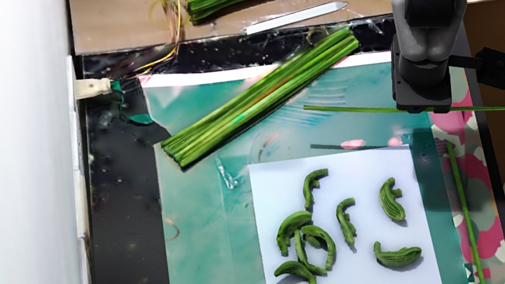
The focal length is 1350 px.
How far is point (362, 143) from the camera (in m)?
1.755
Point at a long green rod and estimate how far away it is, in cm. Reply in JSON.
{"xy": [334, 108], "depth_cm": 170.3}
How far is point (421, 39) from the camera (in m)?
1.558
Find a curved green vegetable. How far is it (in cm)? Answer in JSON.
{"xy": [343, 223], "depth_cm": 166.7}
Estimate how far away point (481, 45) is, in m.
1.995
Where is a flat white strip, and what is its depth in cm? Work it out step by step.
Position in the image: (323, 8)
Endpoints: (246, 30), (347, 3)
Apparent size = √((347 - 246)² + (30 - 3)²) = 105 px
Actual size ≈ 14.6 cm
Distance from the camera = focal length · actual size / apparent size = 1350 · 14.6 / 105 = 187.7 cm
